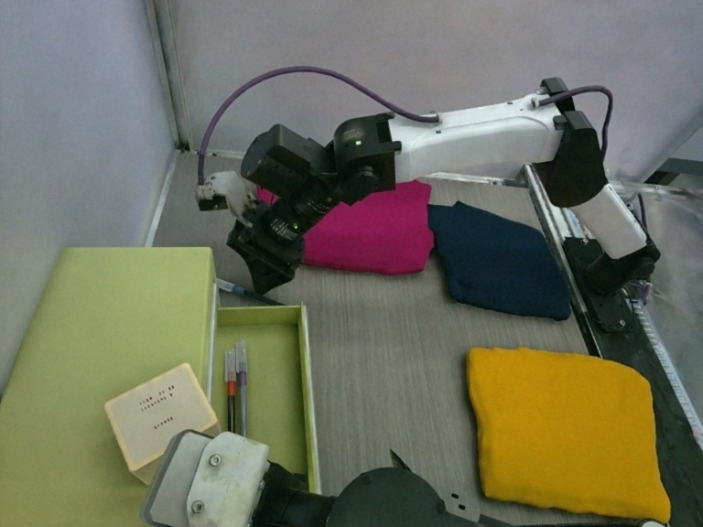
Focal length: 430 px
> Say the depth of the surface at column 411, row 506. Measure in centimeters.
19.1 centimetres, roughly.
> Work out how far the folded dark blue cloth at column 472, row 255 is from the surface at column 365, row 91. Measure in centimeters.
My estimate is 37.5 centimetres.
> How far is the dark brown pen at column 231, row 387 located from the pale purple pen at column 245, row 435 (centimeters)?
roughly 6.0 centimetres
